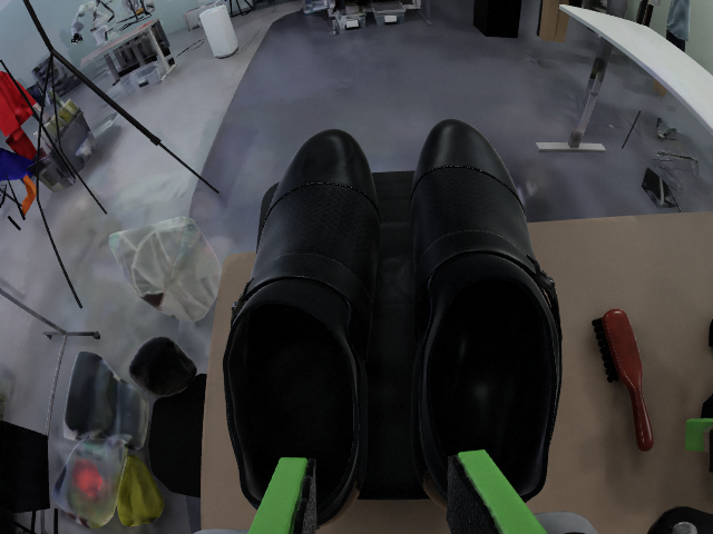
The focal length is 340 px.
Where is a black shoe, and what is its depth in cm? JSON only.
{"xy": [308, 415], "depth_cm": 19.4}
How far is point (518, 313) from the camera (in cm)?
20.5
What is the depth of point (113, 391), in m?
1.063
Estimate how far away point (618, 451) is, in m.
0.229
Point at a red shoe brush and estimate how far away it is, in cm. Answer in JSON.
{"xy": [623, 353], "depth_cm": 25.4}
